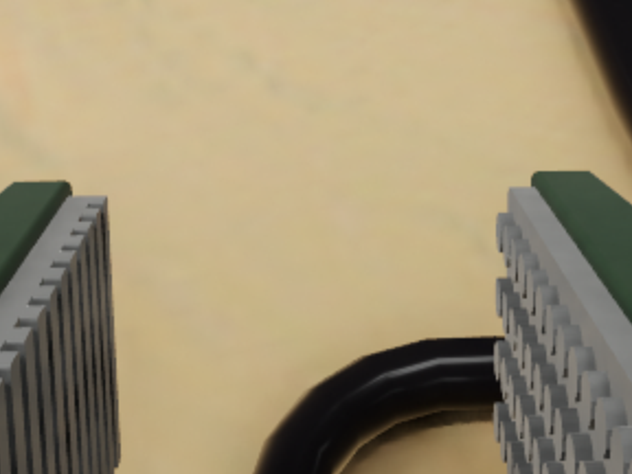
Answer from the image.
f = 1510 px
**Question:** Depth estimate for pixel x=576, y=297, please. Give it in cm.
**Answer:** Maybe 9 cm.

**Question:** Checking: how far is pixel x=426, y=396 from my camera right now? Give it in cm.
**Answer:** It's 15 cm away.

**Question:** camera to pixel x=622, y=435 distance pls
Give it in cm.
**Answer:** About 7 cm from the camera.

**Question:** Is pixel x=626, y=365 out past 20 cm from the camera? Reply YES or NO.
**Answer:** NO

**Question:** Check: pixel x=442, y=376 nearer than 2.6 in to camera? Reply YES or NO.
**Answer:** NO

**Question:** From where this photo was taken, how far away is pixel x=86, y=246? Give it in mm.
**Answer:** It's roughly 106 mm from the lens.

